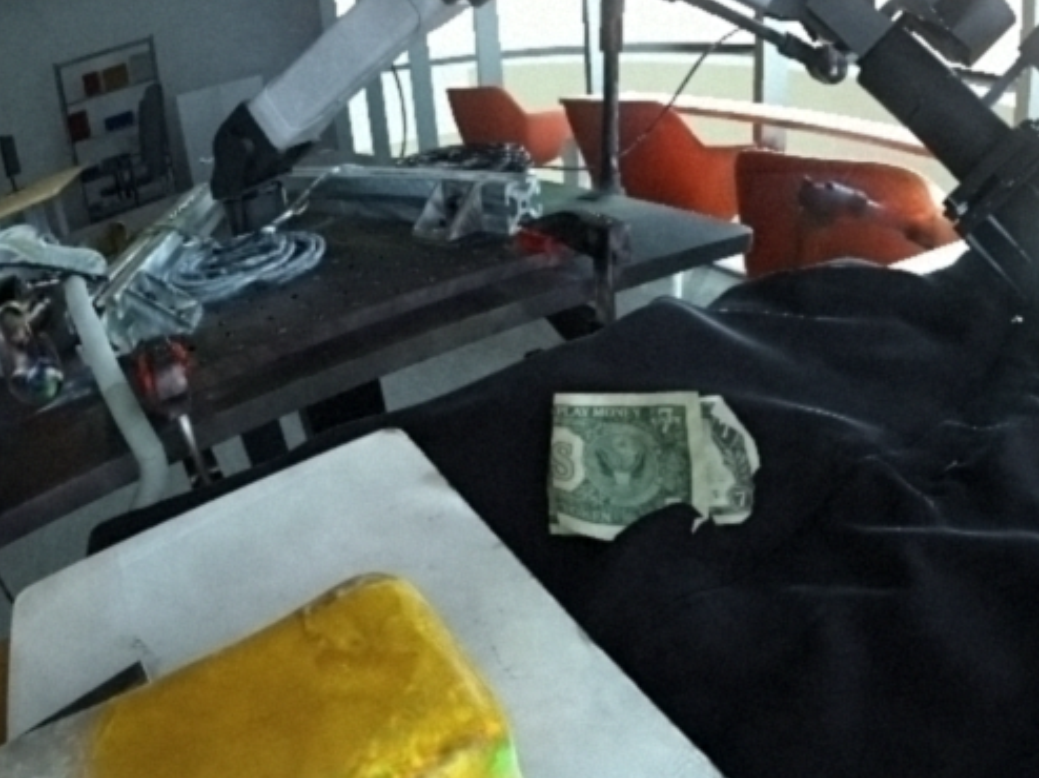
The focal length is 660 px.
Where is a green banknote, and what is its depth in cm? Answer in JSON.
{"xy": [646, 459], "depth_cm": 26.9}
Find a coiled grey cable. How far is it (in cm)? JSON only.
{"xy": [272, 274], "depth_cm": 41.3}
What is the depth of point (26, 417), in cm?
31.7
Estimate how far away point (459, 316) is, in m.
0.37
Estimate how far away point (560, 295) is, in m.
0.40
